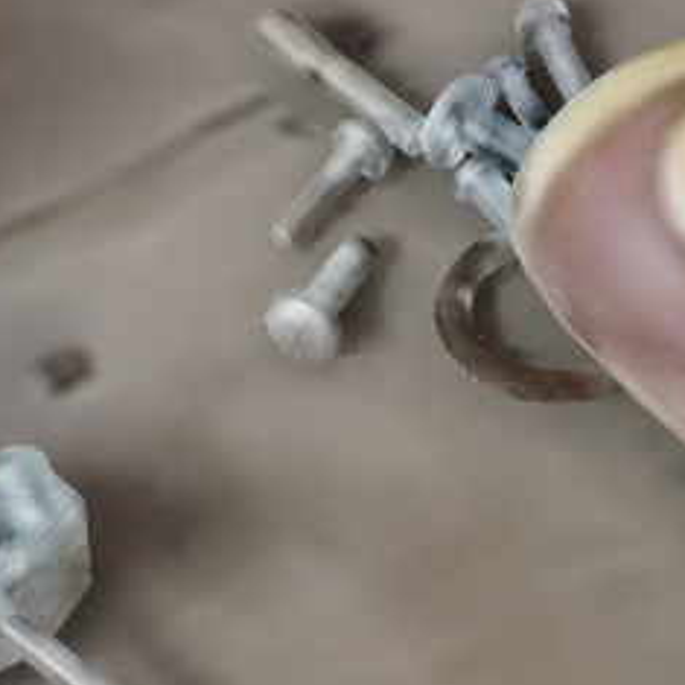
Operator: Need depth of the surface at x=333, y=188 from the camera. Answer in a sentence.
Robot: In camera coordinates, the surface at x=333, y=188 has a depth of 56.6 cm.
Operator: Along the viewing direction, how far away is the curved brown ring @ x=467, y=354? Answer in a sentence.
Robot: The camera's distance to the curved brown ring @ x=467, y=354 comes out to 55.1 cm.
Operator: Find the distance between the surface at x=208, y=680 and the surface at x=666, y=103. Answer in a sentence.
Robot: Going straight from the surface at x=208, y=680 to the surface at x=666, y=103 covers 6.9 cm.
Operator: How far apart, point to point, are the surface at x=389, y=564 and the curved brown ring @ x=467, y=354? Answer in a sentence.
Robot: The real-world distance between the surface at x=389, y=564 and the curved brown ring @ x=467, y=354 is approximately 2.5 cm.
Operator: Need depth of the surface at x=666, y=103 from the camera. Answer in a sentence.
Robot: The image puts the surface at x=666, y=103 at a depth of 53.1 cm.
Operator: What's the depth of the surface at x=202, y=225 in this frame? Answer in a sentence.
Robot: The z-distance from the camera to the surface at x=202, y=225 is 56.8 cm.
Operator: Depth reading at the surface at x=517, y=668? Answer in a sentence.
Robot: The camera's distance to the surface at x=517, y=668 comes out to 53.0 cm.
Operator: Straight-line distance, the surface at x=30, y=214 to the surface at x=333, y=188? Answer in a sentence.
Robot: distance from the surface at x=30, y=214 to the surface at x=333, y=188 is roughly 3.1 cm
